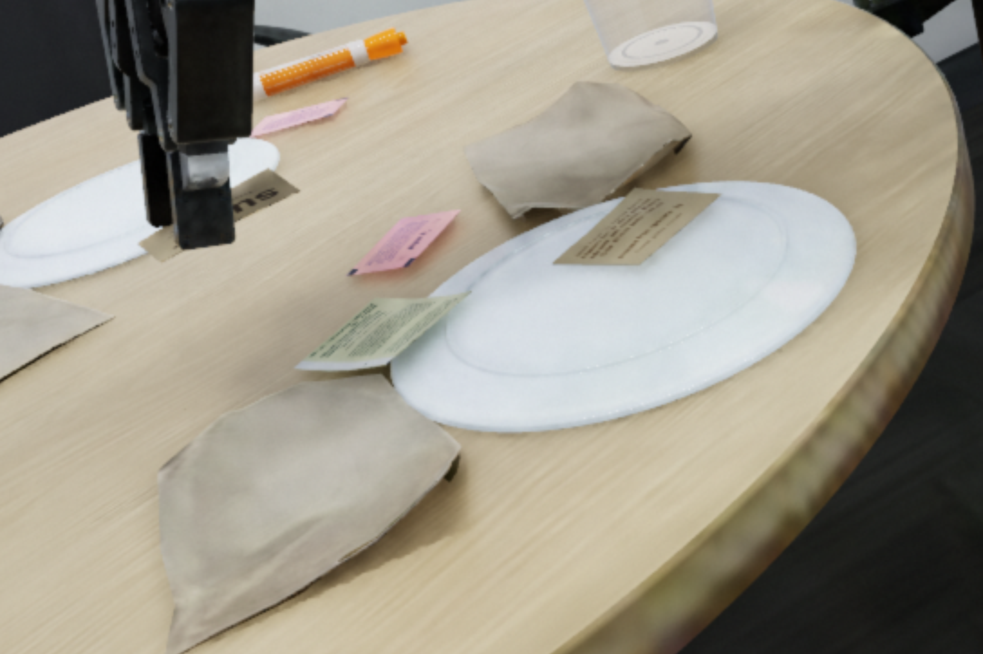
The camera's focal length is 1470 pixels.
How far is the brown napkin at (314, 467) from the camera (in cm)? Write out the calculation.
Real size ≈ 10.4 cm
Edges: (164, 568), (409, 405)
Size in pixels = √((409 - 164)² + (568 - 405)²) = 294 px
Distance = focal length × real size / size in pixels = 1470 × 10.4 / 294 = 52.0 cm
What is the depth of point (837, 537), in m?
1.602
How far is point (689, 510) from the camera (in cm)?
44.0
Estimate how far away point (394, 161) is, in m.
0.816
